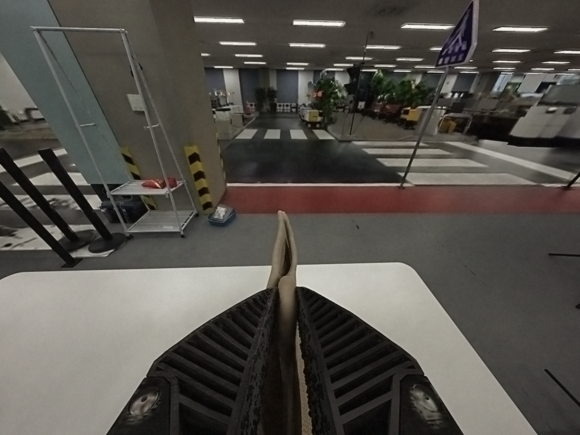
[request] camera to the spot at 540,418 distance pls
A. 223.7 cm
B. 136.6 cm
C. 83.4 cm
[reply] C
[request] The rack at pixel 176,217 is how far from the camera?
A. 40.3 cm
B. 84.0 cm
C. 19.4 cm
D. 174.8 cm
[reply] D
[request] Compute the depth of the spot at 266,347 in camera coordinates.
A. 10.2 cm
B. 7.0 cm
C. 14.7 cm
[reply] B
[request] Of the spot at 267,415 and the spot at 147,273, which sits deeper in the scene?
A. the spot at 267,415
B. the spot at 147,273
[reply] B
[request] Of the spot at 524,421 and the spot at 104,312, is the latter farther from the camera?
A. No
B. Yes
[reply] B
